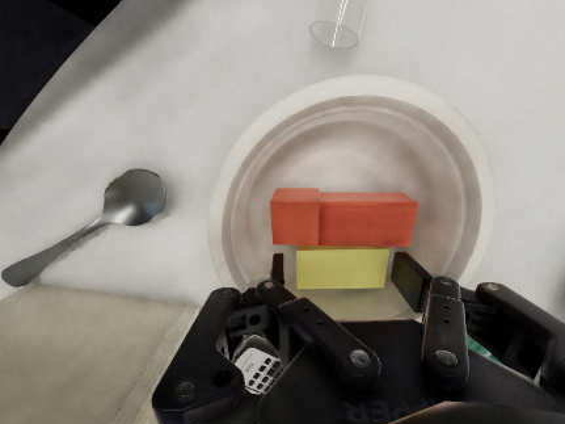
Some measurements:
Prompt: Is the silver spoon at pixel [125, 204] rightward of where the gripper currently is?
Response: No

Prompt: Would the silver spoon remain out ahead of the end effector after it moves 5.9 centimetres forward?
Response: No

Prompt: Determine if the end effector, advanced 1.6 centimetres along its pointing direction, would still be short of the spot at pixel [555, 61].
Response: Yes

Prompt: How far do I shift left or right to line up with the spot at pixel [178, 74]?
Response: It's 9.9 centimetres to the left.

Prompt: Is the gripper to the left of the spot at pixel [555, 61] in the image?
Response: Yes

